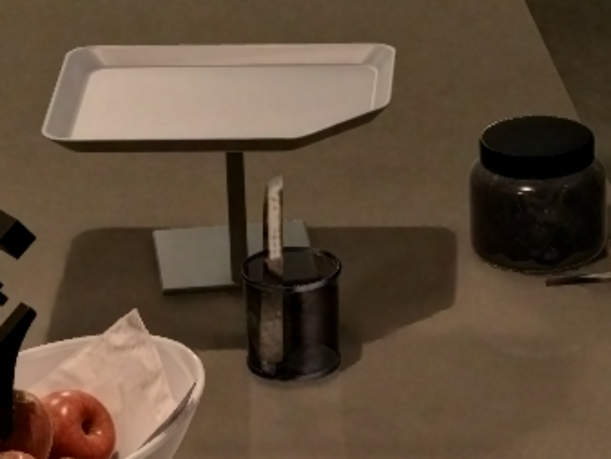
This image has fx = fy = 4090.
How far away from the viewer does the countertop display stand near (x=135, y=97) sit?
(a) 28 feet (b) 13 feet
(b) 13 feet

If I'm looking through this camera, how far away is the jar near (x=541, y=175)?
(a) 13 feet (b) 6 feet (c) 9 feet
(a) 13 feet

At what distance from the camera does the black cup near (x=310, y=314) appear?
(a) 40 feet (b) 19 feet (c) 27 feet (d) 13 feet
(d) 13 feet

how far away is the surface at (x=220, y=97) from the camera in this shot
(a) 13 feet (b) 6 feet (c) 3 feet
(a) 13 feet

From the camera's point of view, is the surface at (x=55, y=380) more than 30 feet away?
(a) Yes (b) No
(b) No

